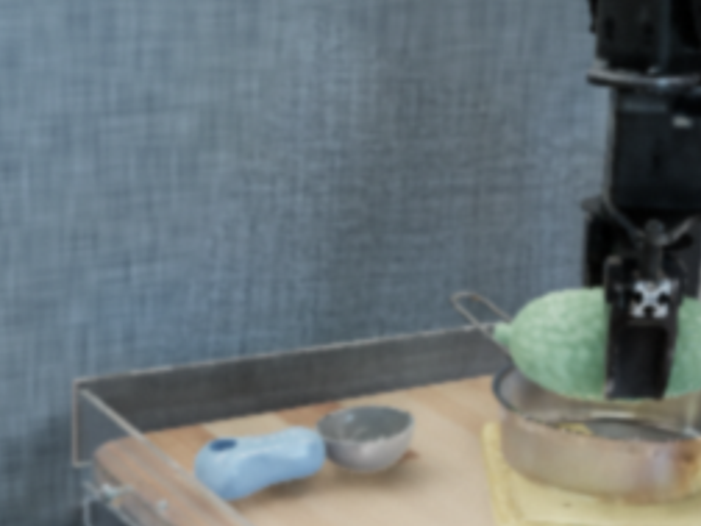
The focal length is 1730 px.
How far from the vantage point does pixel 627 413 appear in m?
0.675

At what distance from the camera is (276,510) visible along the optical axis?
23.56 inches

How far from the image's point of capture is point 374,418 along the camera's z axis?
646mm

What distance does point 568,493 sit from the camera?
0.600m

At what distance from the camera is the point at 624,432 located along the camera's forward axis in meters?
0.665

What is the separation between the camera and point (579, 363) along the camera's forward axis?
1.984 ft

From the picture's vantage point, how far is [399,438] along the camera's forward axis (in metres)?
0.617

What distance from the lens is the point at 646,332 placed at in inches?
23.27
